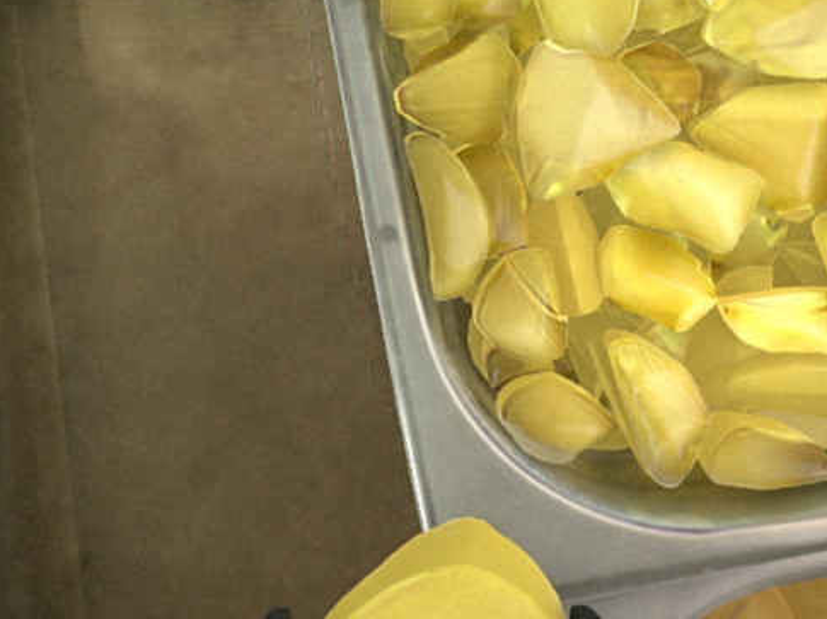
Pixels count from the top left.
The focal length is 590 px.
In gripper coordinates, how is the potato wedge at (711, 217) offset from the fingertips in mm?
84 mm right / 57 mm up / 93 mm forward
